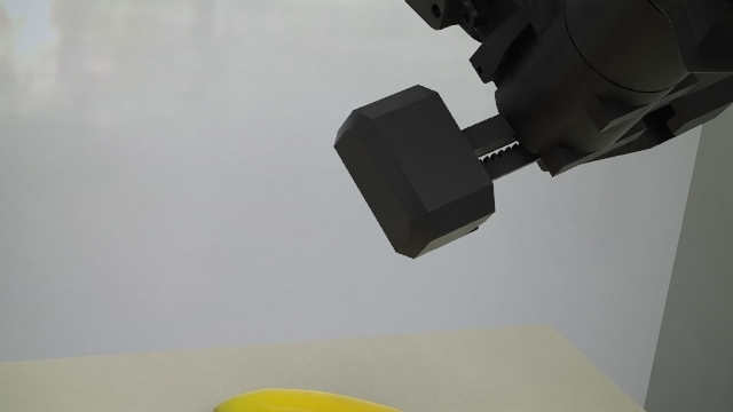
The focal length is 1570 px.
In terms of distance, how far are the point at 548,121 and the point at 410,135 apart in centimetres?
5.6

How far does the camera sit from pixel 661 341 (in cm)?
157.8

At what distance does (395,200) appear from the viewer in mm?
612

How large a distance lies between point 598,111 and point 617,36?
0.039 meters

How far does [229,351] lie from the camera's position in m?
1.110

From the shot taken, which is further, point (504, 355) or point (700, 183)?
point (700, 183)

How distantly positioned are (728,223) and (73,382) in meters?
0.693

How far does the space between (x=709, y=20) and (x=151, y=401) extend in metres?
0.587

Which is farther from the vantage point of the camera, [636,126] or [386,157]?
[636,126]

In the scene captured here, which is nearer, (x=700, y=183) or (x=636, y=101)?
(x=636, y=101)

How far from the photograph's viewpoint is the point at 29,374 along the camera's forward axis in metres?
1.043

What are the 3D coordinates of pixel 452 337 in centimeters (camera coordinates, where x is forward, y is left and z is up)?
(117.8, -6.5, -9.8)

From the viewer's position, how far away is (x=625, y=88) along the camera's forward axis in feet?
1.950

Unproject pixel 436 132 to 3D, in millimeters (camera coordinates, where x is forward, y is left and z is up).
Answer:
(624, -28, 29)

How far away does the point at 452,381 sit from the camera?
3.639ft

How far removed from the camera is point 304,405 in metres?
0.984

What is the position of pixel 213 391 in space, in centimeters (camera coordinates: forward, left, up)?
(105.2, 10.2, -12.5)

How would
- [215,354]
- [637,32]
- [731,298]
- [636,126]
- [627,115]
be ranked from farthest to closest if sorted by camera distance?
[731,298], [215,354], [636,126], [627,115], [637,32]

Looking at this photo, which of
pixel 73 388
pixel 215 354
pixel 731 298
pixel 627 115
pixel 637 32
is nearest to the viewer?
pixel 637 32

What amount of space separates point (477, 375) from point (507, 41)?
52.9 cm

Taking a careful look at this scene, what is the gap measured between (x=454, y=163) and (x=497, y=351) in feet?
1.839

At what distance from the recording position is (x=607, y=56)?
0.584 m

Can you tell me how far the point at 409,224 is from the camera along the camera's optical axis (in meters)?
0.610
